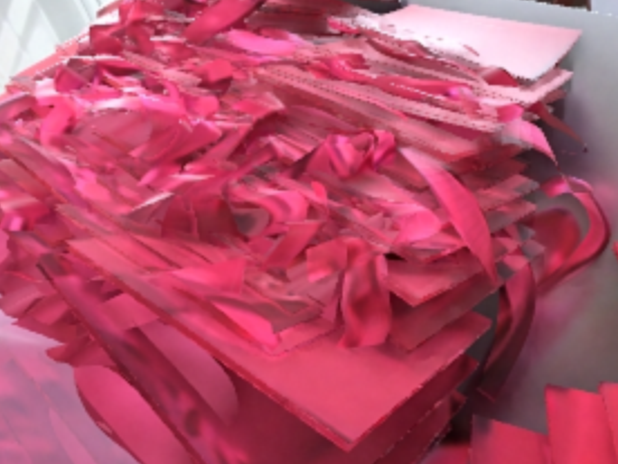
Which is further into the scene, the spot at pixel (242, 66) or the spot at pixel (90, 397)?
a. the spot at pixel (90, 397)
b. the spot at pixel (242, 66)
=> b.
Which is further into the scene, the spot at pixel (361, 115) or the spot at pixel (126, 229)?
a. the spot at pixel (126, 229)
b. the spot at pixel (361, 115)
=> b.
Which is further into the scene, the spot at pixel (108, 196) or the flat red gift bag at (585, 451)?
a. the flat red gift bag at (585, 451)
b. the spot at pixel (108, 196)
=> b.
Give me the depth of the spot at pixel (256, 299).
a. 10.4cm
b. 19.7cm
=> b.
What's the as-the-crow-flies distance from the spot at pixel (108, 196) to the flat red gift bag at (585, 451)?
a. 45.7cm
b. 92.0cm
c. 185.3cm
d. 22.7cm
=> d.
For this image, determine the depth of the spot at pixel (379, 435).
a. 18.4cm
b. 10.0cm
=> a.
